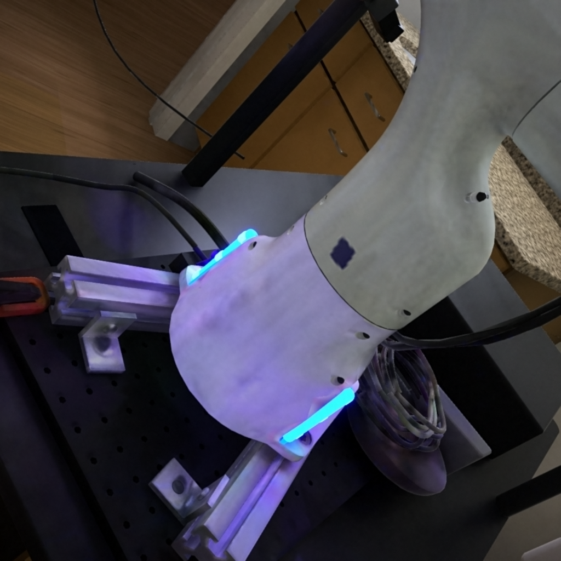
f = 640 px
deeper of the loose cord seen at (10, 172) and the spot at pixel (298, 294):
The loose cord seen at (10, 172).
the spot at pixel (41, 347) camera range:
49 cm.
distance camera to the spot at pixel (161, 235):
70 cm.
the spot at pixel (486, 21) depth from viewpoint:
36 cm.
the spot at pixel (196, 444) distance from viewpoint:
54 cm.
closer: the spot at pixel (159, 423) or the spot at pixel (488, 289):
The spot at pixel (159, 423).
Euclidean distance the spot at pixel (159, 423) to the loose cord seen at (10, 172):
24 cm.
